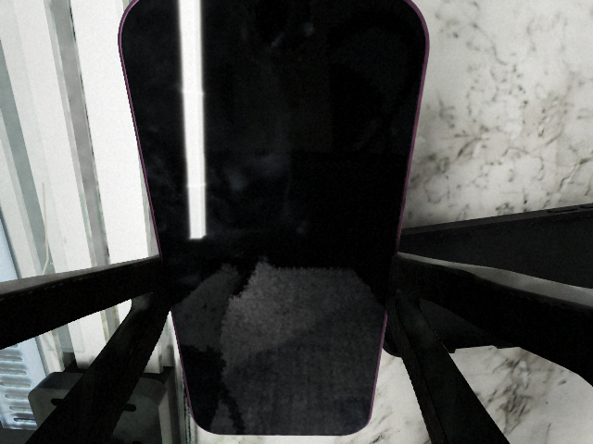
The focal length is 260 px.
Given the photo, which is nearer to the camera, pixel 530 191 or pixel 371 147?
pixel 371 147

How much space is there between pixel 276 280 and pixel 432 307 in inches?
4.19

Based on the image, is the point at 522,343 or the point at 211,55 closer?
the point at 522,343

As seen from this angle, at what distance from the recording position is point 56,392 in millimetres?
137

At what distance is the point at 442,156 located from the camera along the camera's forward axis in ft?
0.39

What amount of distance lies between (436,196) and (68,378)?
21.8cm

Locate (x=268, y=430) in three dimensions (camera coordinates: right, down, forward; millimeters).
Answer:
(-11, 84, 104)

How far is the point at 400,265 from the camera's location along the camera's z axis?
0.229 ft

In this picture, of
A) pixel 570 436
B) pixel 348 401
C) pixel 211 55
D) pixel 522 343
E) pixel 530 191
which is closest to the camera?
pixel 522 343

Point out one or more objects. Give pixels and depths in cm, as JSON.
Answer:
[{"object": "black phone", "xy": [290, 96], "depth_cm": 6.2}]

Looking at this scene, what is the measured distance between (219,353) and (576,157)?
0.17m

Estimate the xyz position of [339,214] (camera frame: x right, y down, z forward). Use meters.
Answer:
(0.012, -0.002, 0.072)

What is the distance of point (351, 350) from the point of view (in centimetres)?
8.9

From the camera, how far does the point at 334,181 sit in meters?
0.07

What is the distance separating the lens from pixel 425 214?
126mm

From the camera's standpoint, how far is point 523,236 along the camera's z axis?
0.13 meters

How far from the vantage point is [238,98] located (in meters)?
0.06

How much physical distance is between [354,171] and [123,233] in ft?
0.40
